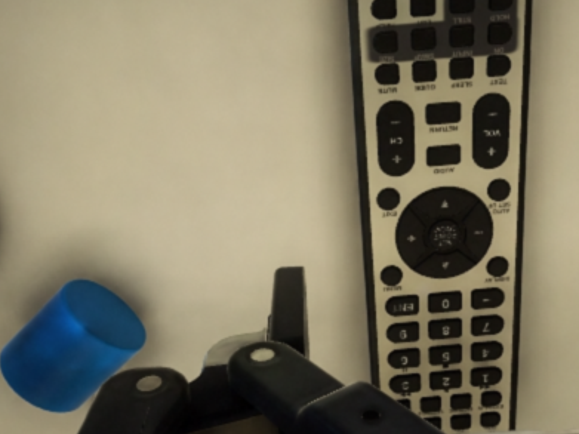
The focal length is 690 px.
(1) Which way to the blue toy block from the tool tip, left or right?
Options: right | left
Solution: left
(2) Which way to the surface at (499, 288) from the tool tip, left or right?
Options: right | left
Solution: right
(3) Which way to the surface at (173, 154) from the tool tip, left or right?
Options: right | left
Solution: left
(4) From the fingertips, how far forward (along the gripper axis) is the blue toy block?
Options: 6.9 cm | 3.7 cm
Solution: 3.7 cm
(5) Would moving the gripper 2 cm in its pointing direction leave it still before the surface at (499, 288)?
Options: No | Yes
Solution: Yes
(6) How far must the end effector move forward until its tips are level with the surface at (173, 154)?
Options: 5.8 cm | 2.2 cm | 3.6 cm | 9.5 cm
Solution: 5.8 cm
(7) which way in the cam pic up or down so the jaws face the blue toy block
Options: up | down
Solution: down
